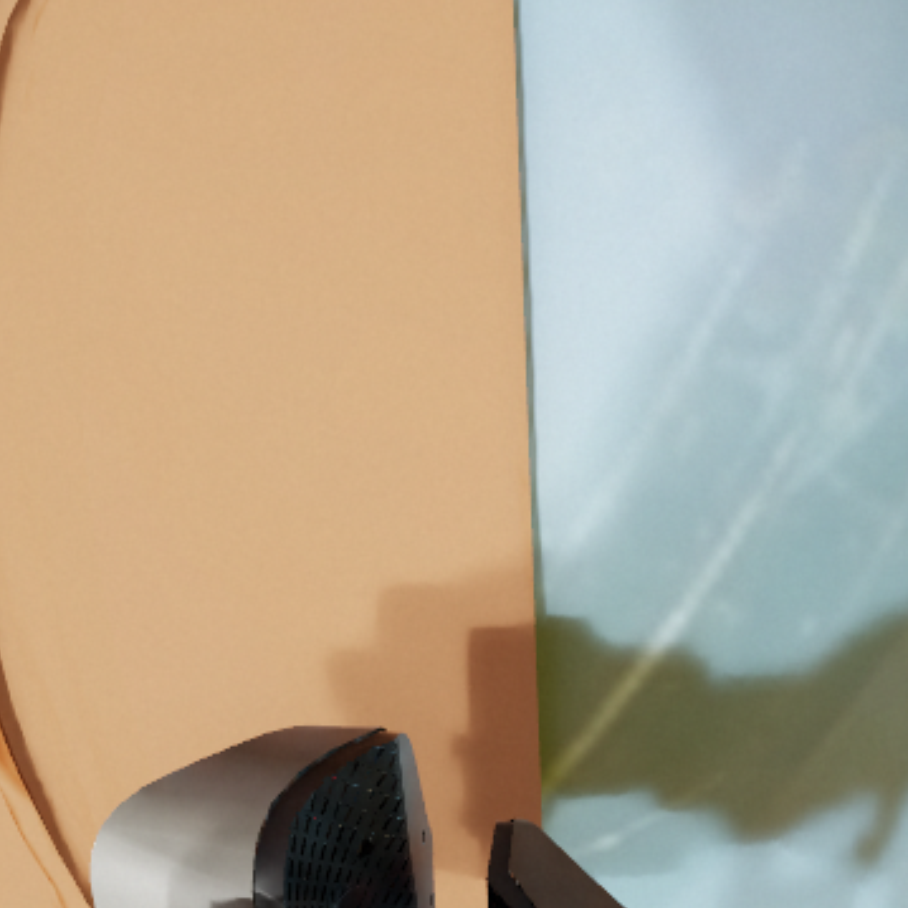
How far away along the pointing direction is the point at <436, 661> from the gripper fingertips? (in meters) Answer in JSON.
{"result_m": 0.013}
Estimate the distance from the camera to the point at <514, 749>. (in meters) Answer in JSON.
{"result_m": 0.090}
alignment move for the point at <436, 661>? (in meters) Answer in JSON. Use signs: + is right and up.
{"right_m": -0.005, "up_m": 0.025}
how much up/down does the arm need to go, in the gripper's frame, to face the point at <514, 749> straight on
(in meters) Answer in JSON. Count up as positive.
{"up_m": 0.008}
